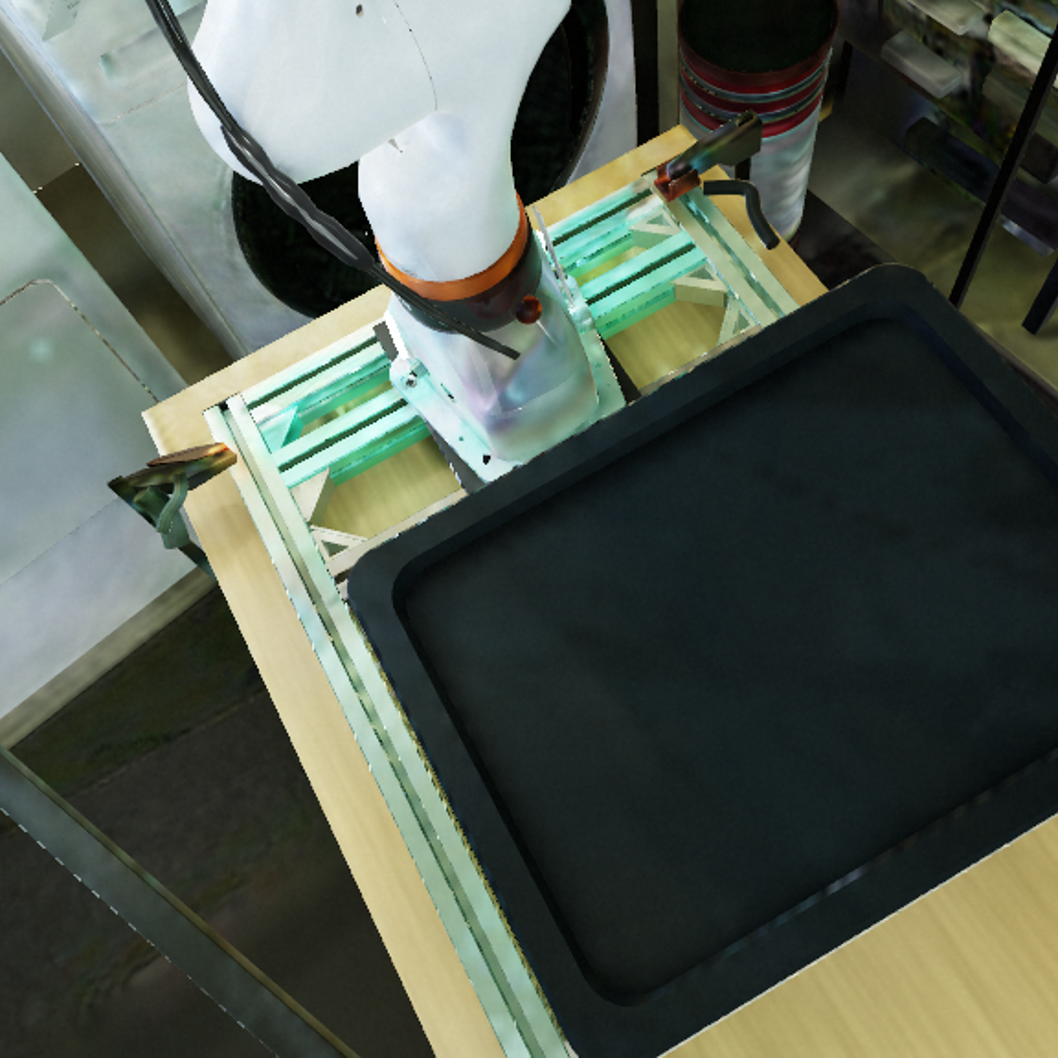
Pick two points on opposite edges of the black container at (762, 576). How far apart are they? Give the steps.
True span ≈ 36.7 cm
Opposite edges: (656, 387), (937, 886)
Apparent span = √((937 - 656)² + (886 - 387)²) = 573 px
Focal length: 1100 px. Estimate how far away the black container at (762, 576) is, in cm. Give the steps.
Depth = focal length · true span / apparent span = 1100 · 36.7 / 573 = 70.5 cm
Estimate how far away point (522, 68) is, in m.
0.693
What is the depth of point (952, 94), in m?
1.652
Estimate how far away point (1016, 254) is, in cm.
192.6
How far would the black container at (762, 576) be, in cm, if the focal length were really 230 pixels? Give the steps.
Depth = focal length · true span / apparent span = 230 · 36.7 / 573 = 14.7 cm
